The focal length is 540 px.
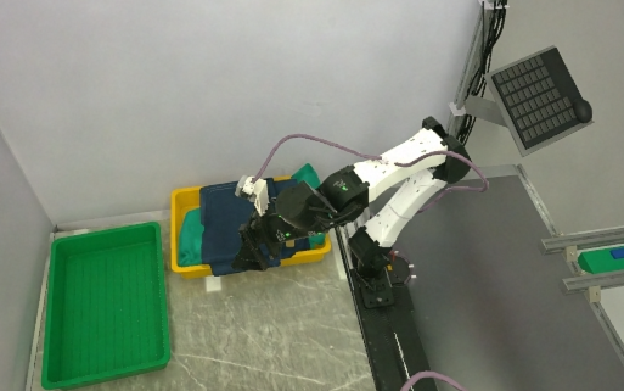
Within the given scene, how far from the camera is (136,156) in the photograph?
1301 millimetres

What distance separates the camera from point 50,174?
1292mm

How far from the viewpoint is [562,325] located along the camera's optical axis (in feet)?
3.999

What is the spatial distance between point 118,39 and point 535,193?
1117mm

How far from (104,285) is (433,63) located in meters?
0.927

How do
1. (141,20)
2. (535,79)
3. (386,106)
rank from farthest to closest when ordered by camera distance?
1. (386,106)
2. (535,79)
3. (141,20)

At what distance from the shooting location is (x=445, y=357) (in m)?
1.164

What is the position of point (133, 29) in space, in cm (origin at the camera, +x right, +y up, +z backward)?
(-34.5, 31.9, -104.8)

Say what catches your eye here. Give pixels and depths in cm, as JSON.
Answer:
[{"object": "teal cloth", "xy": [195, 228], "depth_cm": 130.4}, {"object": "keyboard", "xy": [532, 89], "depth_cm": 119.5}, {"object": "green tray", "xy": [94, 311], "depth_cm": 122.8}, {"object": "yellow tray", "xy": [184, 197], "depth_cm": 139.8}]

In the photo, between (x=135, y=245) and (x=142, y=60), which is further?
(x=135, y=245)

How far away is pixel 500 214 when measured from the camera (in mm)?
1423

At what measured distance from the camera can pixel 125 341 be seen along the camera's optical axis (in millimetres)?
1181

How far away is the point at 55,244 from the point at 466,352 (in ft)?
3.202

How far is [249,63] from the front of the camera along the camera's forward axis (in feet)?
3.790

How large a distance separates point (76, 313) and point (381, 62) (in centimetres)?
89.4

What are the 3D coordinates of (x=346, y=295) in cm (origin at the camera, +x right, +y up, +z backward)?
(8.0, -23.5, -126.3)

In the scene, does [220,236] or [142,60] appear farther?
[220,236]

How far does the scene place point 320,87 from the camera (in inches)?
48.72
